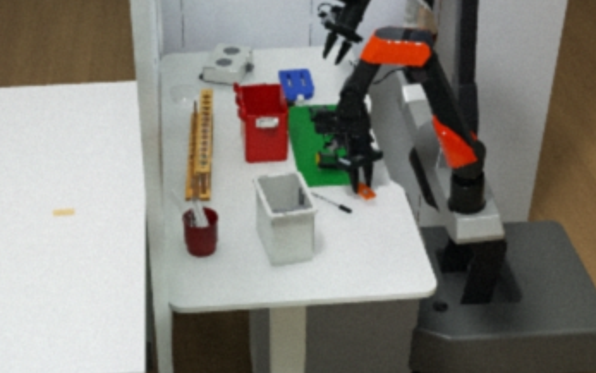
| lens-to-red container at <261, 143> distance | 2.57 metres |
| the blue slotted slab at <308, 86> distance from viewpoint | 2.90 metres |
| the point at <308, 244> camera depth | 2.24 metres |
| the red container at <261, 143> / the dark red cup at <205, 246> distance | 0.41 metres |
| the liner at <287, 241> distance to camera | 2.22 metres |
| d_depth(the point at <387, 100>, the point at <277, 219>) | 1.13 metres |
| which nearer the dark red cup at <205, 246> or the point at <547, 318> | the dark red cup at <205, 246> |
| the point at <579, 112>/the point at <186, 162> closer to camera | the point at <186, 162> |
